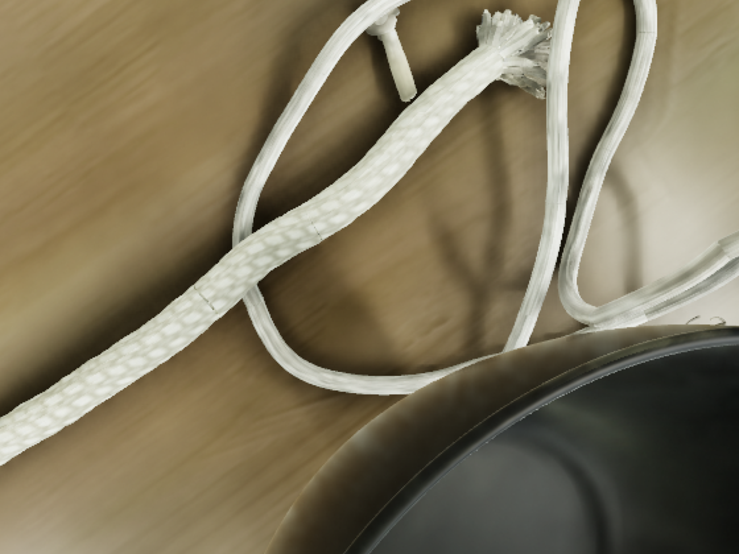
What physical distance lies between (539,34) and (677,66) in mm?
60

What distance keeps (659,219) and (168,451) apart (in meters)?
0.189

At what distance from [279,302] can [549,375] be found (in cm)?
13.9

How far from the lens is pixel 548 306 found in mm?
276

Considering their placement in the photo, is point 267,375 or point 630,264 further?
point 630,264

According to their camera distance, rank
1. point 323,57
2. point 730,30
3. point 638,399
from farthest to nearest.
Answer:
point 730,30 → point 323,57 → point 638,399

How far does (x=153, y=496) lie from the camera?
0.815ft

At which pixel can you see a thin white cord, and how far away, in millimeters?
(725, 259), 212 millimeters

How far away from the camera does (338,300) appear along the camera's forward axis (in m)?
0.254

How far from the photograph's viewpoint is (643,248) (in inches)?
11.10

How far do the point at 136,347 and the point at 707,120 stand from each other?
0.208 metres

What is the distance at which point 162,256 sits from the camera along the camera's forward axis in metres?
0.235

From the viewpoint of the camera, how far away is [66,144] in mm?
221

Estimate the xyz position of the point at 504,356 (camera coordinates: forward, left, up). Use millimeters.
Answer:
(145, -25, -15)

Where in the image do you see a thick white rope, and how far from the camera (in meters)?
[331,211], 0.229 meters

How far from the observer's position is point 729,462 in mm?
204

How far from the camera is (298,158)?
242 mm

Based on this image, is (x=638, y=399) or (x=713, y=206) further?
(x=713, y=206)

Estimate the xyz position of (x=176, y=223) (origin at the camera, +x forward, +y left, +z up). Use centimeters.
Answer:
(23.5, 6.2, 1.7)
